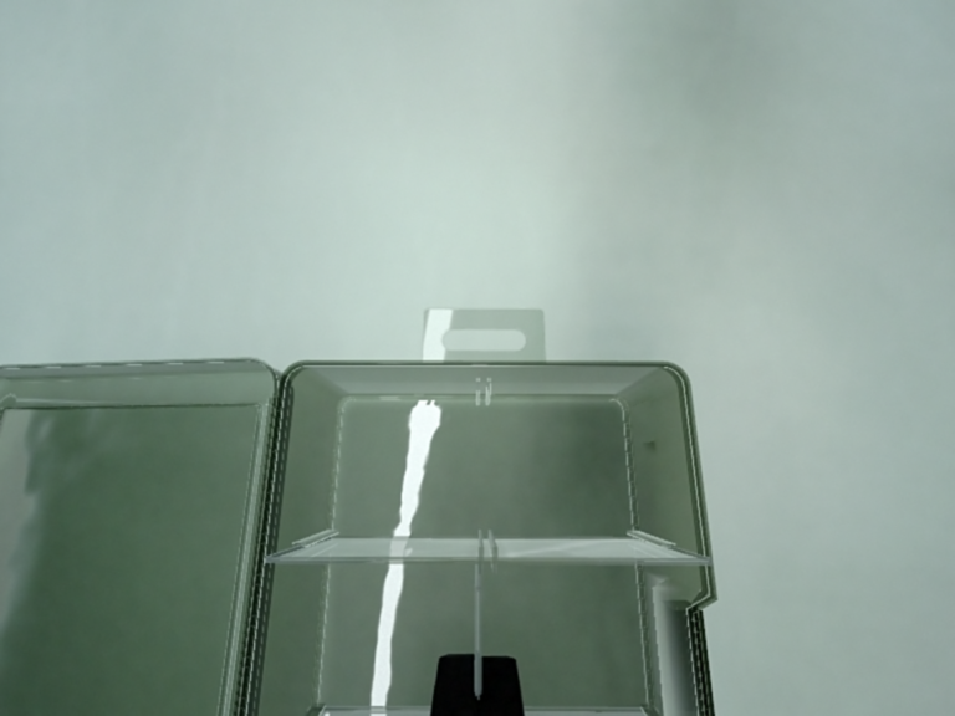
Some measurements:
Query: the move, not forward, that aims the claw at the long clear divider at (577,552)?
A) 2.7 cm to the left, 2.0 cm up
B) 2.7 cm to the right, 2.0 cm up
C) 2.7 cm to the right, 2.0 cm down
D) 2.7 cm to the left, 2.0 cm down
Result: B
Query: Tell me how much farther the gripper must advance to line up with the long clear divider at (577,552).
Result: 1.4 cm
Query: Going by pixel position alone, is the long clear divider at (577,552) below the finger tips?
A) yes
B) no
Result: B
